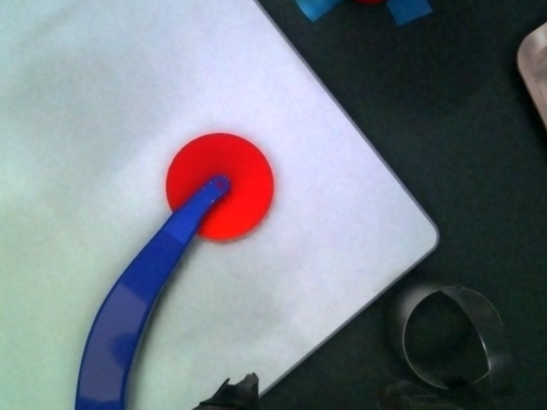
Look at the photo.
Operator: lateral/vertical alignment correction for the blue handled utensil at pixel 231,186
(in m)
Robot: Move the gripper 0.04 m left and 0.06 m up.
Operator: How much left-right adjustment before the fingers are lined up with point 451,324 in m?
Robot: 0.09 m right.
Operator: how far left-right is the metal cylinder at pixel 491,355 relative to the hand
(in m)
Robot: Probably 0.08 m right.
Operator: How far is the blue handled utensil at pixel 231,186 in front of your fingers, counting only the direction they point in m?
Robot: I'd say 0.09 m.
Operator: Need to know: does aligning with point 39,311 require a leftward move of the jaws? True or false?
Robot: True
Operator: So how far away from us is the metal cylinder at pixel 491,355 in this picture in m?
Robot: About 0.16 m from the camera.
